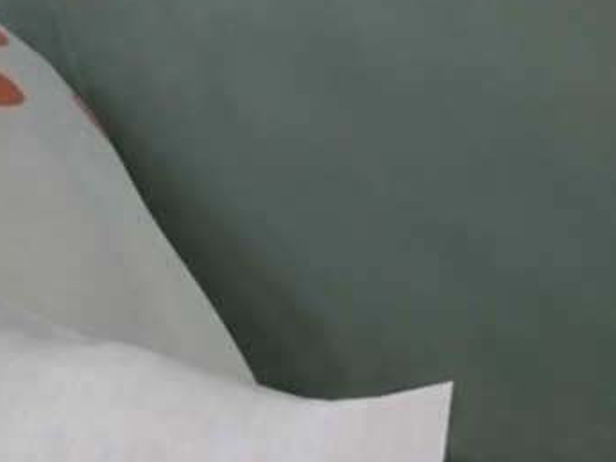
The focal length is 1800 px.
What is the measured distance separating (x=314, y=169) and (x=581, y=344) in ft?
0.38

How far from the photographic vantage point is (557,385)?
1.098 ft

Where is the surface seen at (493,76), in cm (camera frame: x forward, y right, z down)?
(32.1, 3.2, -2.7)

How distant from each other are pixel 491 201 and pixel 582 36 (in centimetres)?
5.6

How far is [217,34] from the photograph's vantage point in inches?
17.96

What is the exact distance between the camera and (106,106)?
57.8 centimetres

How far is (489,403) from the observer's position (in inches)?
14.38

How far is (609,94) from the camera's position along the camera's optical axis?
286 millimetres

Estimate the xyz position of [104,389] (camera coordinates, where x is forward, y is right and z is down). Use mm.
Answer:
(107, -12, 9)

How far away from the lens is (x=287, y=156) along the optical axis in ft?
1.43

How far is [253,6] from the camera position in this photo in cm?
42.5

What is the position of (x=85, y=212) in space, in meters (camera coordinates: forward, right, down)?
(0.358, -0.044, -0.004)

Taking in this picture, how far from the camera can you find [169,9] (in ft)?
1.58

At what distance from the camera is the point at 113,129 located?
57.9 centimetres
